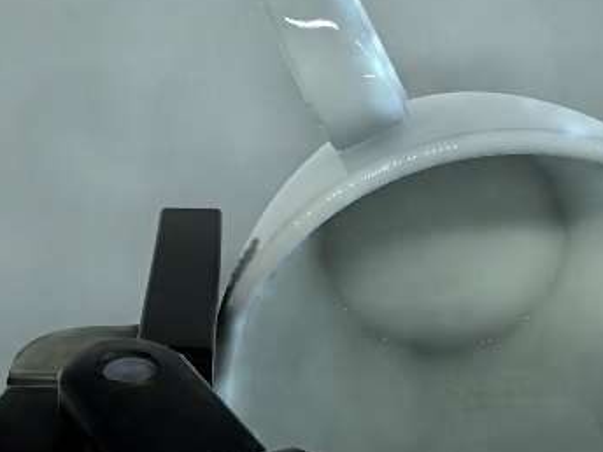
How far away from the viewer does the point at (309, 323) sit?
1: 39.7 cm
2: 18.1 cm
2: 18.1 cm
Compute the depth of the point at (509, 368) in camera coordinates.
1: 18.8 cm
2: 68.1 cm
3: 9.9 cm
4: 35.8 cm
1: 18.8 cm
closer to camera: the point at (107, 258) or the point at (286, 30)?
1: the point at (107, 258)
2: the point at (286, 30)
2: the point at (286, 30)
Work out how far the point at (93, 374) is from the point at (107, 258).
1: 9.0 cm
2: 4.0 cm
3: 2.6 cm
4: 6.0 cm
1: 9.0 cm
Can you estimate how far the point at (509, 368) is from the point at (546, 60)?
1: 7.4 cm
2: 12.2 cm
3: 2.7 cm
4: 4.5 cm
4: 4.5 cm
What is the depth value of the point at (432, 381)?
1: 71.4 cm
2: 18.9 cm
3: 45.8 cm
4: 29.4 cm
2: 18.9 cm
